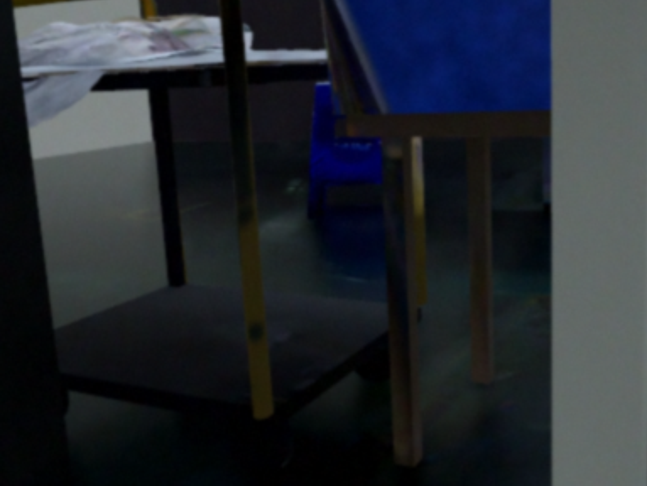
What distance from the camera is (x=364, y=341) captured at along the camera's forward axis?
1.194 meters

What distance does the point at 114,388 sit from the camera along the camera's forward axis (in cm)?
109.6

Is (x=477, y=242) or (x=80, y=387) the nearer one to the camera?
(x=80, y=387)

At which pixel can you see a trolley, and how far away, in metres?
[276,373], 1.090 metres

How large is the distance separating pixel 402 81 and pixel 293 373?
41.2cm

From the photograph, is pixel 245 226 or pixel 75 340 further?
pixel 75 340

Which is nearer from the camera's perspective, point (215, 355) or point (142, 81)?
point (142, 81)

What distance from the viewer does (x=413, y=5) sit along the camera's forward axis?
89.8cm

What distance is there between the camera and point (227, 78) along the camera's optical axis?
869mm

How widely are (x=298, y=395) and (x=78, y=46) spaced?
55.6 centimetres

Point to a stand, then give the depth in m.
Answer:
(480,230), 1.264 m

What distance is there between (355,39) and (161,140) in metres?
0.662

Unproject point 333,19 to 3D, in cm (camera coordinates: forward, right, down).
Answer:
(95.1, 1.2, -26.2)

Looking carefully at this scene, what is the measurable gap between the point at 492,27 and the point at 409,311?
0.360m

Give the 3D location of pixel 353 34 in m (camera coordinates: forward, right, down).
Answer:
(0.943, 0.035, -0.242)

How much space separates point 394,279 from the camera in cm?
101.6

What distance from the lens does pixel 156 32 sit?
3.953ft

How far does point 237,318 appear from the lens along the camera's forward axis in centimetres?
134.7

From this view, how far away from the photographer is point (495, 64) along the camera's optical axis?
0.868 meters
